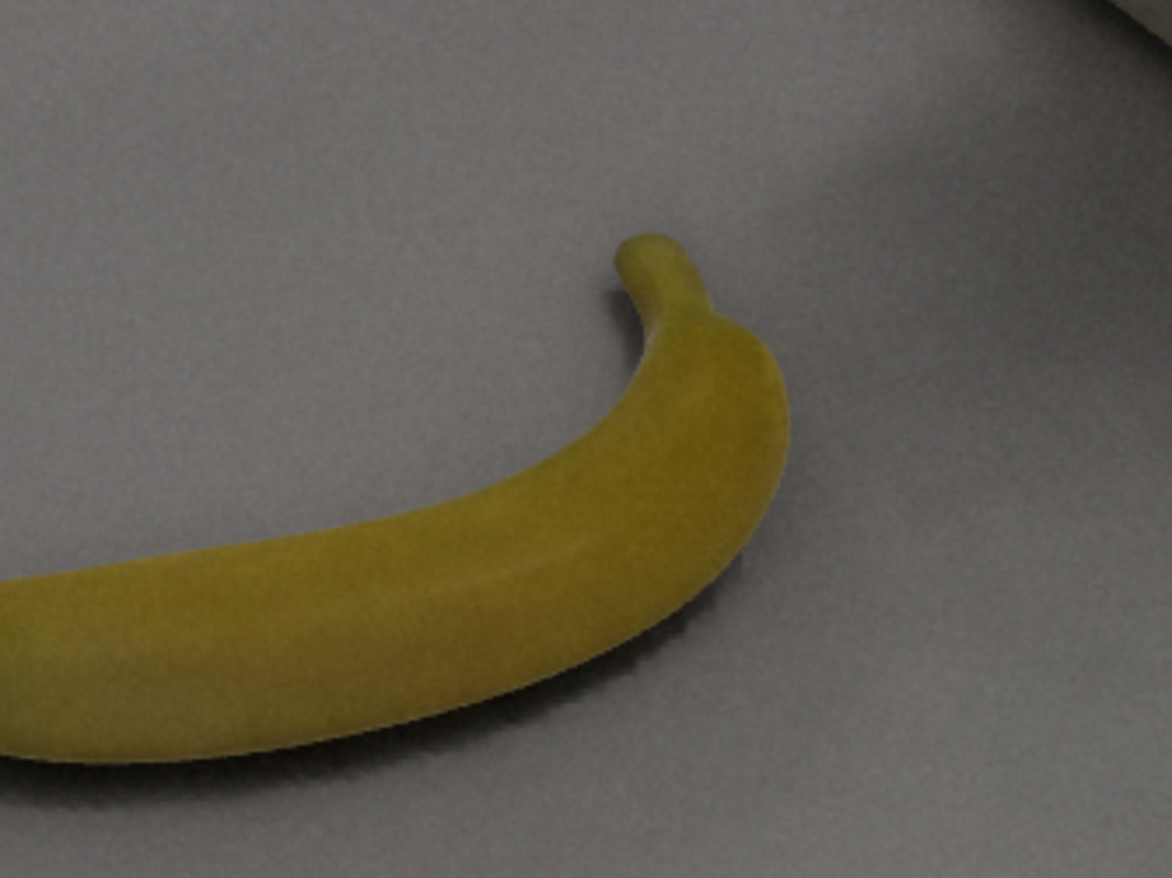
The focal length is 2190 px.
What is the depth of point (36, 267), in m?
0.479
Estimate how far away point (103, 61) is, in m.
0.521
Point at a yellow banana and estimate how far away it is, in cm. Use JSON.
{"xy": [15, 659], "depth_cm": 38.3}
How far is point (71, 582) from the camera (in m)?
0.392
